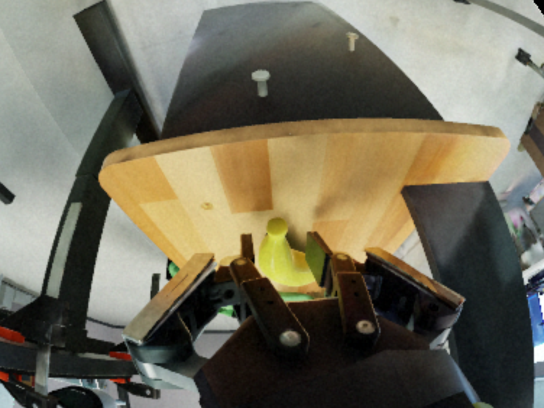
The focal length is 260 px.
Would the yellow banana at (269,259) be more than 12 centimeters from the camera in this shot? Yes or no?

Yes

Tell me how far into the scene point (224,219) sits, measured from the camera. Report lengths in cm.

18.2 centimeters

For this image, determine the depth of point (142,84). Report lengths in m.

0.614 meters

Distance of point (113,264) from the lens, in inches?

65.8 inches

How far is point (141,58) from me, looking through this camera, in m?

0.550 meters

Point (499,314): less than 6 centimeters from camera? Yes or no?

No

